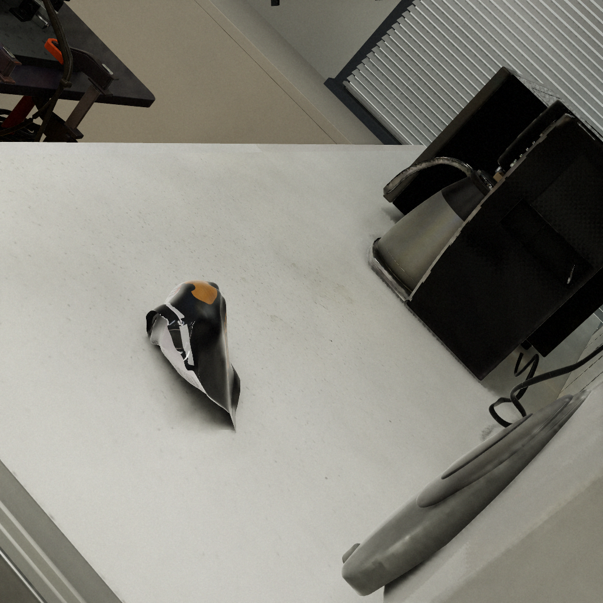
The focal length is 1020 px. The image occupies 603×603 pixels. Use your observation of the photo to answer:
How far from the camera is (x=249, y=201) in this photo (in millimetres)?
1403

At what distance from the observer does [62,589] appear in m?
0.642

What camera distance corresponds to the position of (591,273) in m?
1.426

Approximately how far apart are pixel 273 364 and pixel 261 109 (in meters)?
1.763

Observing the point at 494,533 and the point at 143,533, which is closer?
the point at 494,533

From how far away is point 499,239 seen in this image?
1467 millimetres

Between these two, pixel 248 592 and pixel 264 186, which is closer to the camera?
pixel 248 592

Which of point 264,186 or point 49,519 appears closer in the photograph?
point 49,519

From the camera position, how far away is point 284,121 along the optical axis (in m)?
2.727

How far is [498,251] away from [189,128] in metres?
1.540

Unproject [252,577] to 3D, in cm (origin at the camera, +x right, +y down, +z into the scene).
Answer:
(-3.8, 21.3, 78.7)

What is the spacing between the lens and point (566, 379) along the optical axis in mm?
1869

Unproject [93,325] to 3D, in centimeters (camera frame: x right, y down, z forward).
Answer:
(-18.3, 2.1, 89.4)

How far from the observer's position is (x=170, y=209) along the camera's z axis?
119.6 cm

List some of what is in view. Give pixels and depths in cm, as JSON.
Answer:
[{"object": "black power cord", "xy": [536, 379], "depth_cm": 115.4}, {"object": "crumpled orange black bag", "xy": [179, 338], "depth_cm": 86.2}, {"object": "grey wall-mounted dispenser", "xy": [484, 481], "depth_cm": 44.9}, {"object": "black coffee maker", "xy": [493, 296], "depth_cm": 148.1}]

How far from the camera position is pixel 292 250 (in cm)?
137.6

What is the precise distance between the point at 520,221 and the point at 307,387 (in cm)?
52.1

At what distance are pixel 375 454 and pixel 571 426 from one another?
66.4 cm
